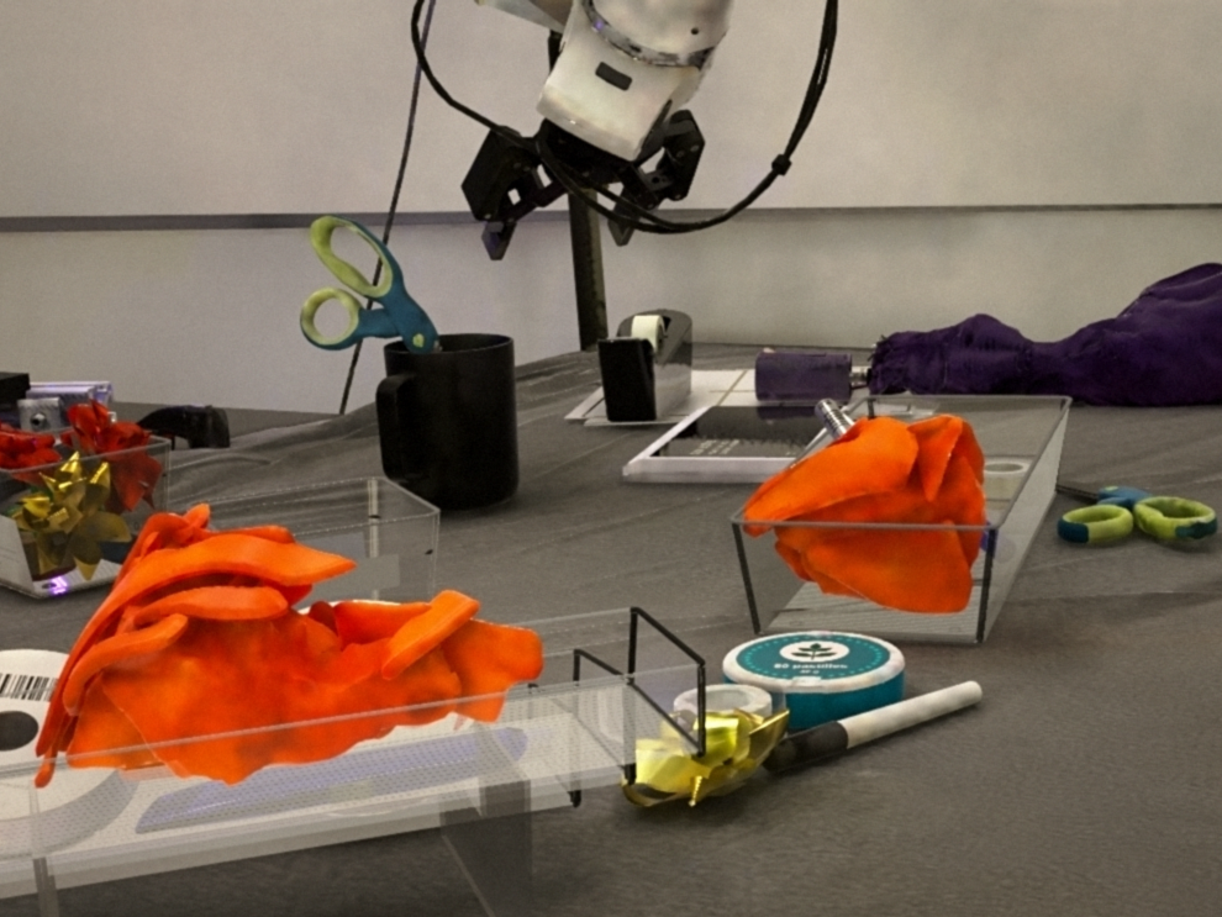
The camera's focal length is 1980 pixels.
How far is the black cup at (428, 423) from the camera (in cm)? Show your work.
Real size ≈ 9.3 cm
Edge pixels: (377, 426), (517, 420)
Size in pixels = √((517 − 377)² + (426 − 420)²) = 140 px
Distance = focal length × real size ÷ size in pixels = 1980 × 9.3 ÷ 140 = 131.5 cm
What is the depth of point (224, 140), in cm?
214.4
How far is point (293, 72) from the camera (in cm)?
207.5
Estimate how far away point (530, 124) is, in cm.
194.6
